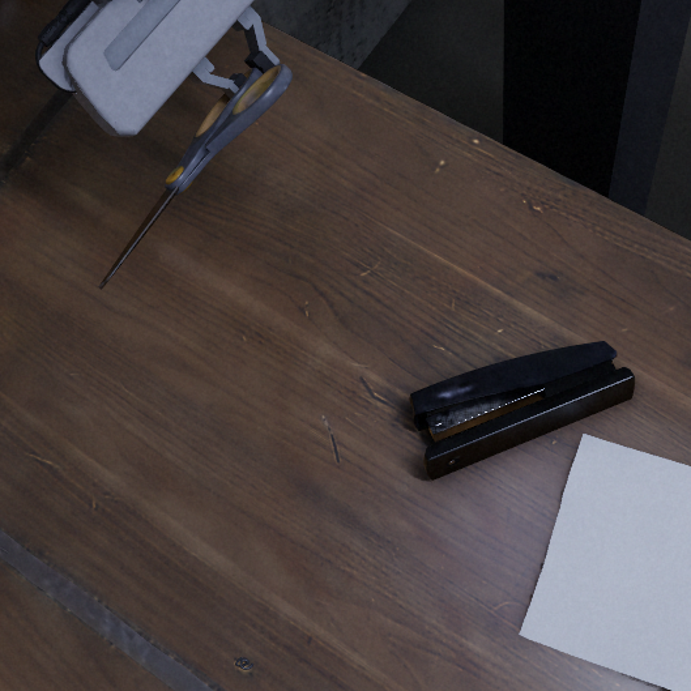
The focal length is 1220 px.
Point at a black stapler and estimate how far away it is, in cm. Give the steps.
Position in the image: (592, 388)
Opposite edges: (431, 433), (612, 360)
Size in the image = sqrt((612 - 431)^2 + (433 - 360)^2) = 195 px
Actual size ≈ 13.6 cm
Depth = focal length * actual size / size in the image = 1220 * 13.6 / 195 = 85.1 cm
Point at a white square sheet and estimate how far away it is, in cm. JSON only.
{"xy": [682, 617], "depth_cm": 80.5}
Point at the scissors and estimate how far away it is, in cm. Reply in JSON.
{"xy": [238, 110], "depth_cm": 83.8}
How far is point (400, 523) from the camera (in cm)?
86.7
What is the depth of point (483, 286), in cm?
92.6
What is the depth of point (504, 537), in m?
0.850
